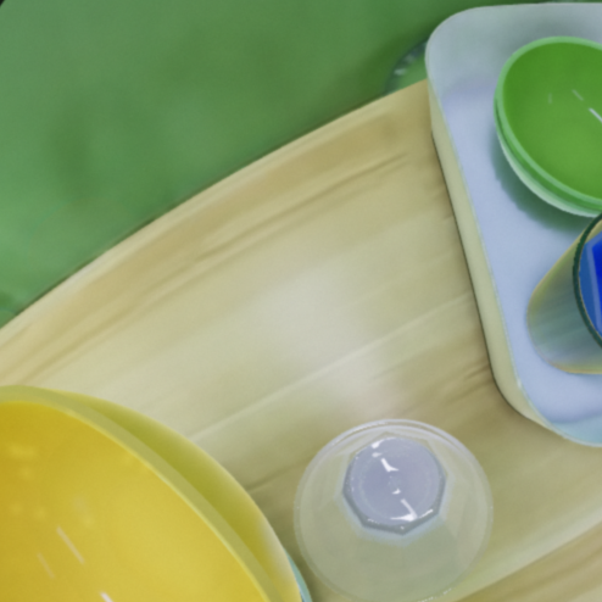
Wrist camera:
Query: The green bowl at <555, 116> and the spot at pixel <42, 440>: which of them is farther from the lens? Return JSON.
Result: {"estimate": "green bowl at <555, 116>"}
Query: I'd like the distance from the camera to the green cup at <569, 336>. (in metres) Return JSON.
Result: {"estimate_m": 0.187}
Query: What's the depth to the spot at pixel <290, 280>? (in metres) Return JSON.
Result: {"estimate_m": 0.302}
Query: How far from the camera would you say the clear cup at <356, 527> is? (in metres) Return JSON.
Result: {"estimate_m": 0.240}
